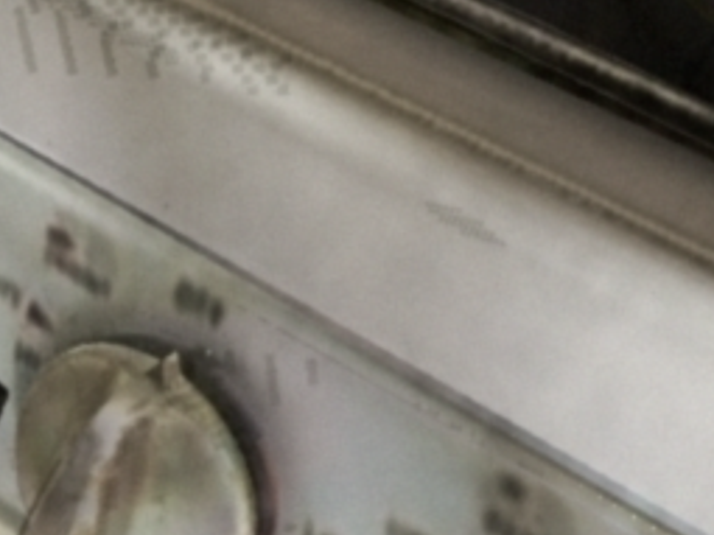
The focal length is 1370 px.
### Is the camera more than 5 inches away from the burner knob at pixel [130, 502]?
Yes

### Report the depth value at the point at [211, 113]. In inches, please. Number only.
8.5

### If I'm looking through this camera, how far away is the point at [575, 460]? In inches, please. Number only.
8.0

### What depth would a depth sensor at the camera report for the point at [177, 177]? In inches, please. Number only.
8.8

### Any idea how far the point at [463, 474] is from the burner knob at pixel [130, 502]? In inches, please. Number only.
2.2

